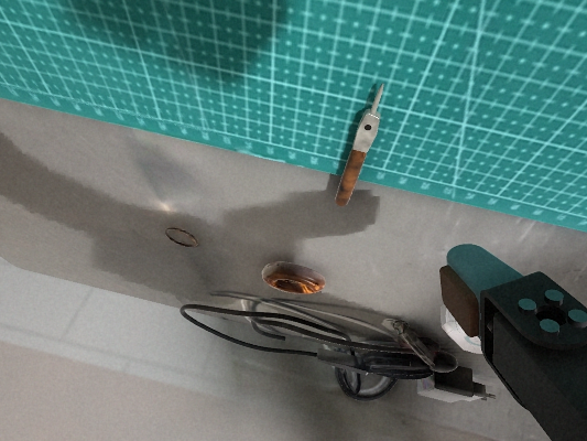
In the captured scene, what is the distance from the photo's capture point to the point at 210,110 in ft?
0.457

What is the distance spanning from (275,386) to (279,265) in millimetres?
226

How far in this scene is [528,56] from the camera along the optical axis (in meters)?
0.094

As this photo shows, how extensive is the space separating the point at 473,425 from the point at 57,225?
0.470 metres

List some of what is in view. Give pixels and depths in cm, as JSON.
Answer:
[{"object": "copper ring", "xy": [304, 278], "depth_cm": 23.0}]

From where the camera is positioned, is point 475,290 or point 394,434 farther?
point 394,434

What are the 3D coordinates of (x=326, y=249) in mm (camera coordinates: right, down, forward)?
(21, 18, 213)

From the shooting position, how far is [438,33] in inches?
3.74

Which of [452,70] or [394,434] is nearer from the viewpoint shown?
[452,70]

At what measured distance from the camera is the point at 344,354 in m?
0.343

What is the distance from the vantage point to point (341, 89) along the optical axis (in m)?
0.117

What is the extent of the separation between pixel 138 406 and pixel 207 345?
0.090 metres

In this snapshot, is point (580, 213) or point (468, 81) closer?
point (468, 81)

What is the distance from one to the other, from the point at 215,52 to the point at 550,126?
11.5 cm

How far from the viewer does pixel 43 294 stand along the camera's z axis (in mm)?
434

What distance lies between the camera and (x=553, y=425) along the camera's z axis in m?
0.077

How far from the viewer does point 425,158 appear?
132mm

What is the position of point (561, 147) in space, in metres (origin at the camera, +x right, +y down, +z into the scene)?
(0.093, -0.025, 0.114)
